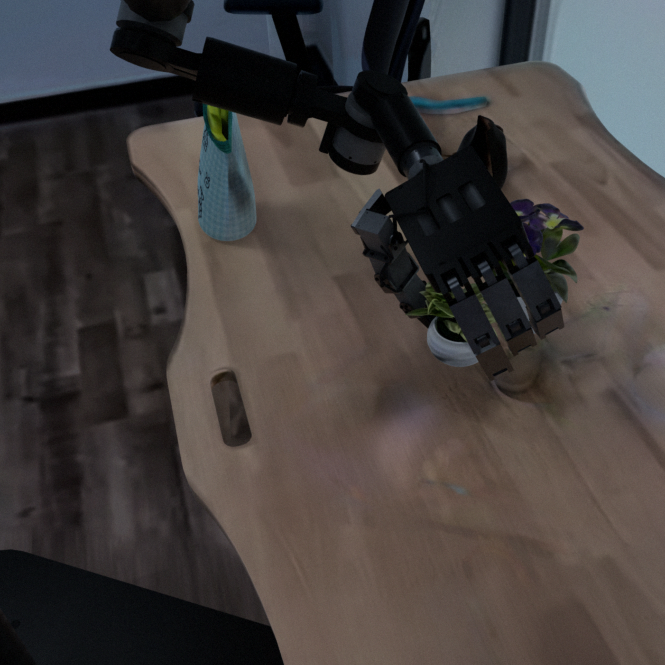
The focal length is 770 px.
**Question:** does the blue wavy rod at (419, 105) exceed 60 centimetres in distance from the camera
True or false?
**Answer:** true

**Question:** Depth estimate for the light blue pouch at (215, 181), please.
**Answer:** 101.6 centimetres.

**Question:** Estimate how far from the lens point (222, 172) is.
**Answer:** The camera is 99.2 centimetres from point (222, 172).

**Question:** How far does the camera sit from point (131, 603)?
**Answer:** About 106.7 centimetres.

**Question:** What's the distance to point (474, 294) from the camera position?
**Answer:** It's roughly 70.9 centimetres from the lens.

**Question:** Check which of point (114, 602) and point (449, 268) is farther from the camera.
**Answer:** Point (114, 602) is more distant.

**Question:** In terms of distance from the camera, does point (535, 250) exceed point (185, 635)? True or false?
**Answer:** false

